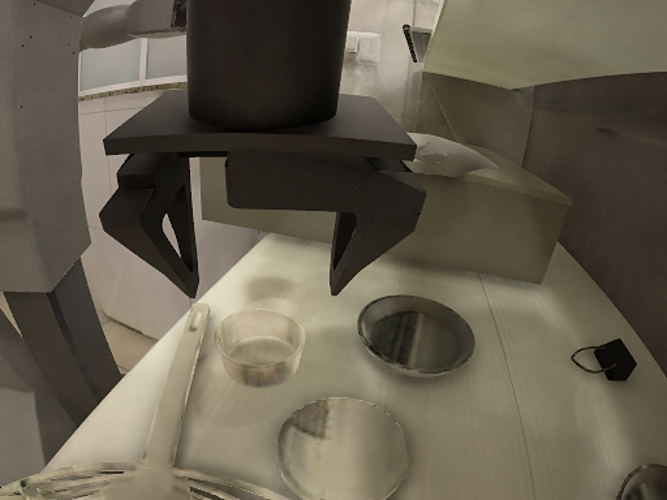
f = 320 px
The offset in depth of the dark round bowl at (429, 323) relative to the small clear cup at (271, 358) is 4.7 centimetres.
Of the two, point (43, 284) and the small black block at (614, 365), the farther is point (43, 284).
The picture puts point (154, 241) at a depth of 11.3 centimetres.
The depth of point (340, 218) is 16.9 centimetres.
The camera sees point (532, 155) at a depth of 62.6 centimetres.
Of point (652, 111) and point (37, 202), the lower depth value goes to point (652, 111).
Point (78, 279) sits 43.3 centimetres from the camera.
